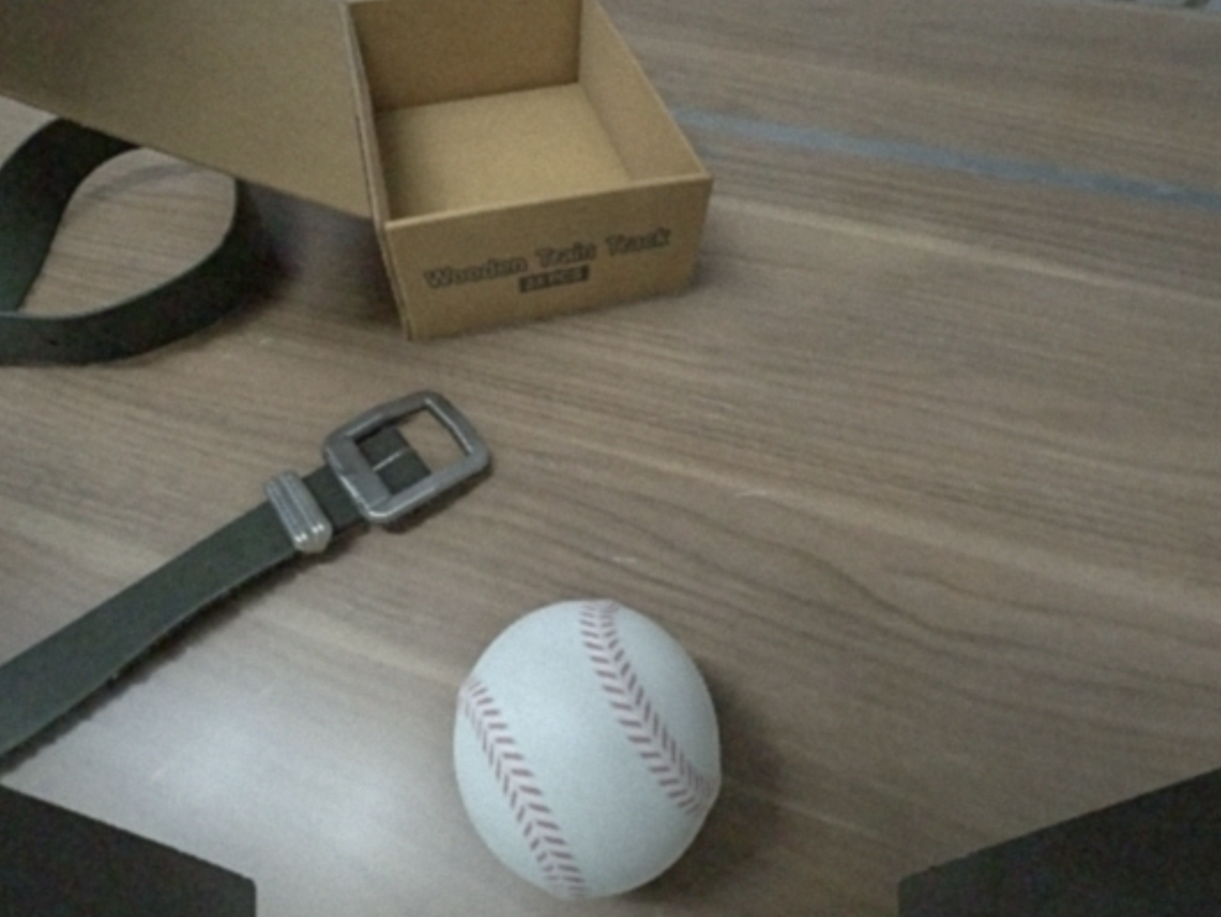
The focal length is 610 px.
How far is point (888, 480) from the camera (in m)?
0.250
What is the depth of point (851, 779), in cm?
19.3
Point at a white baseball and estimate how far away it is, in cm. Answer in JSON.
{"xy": [607, 766], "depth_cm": 13.4}
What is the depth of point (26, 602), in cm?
22.5
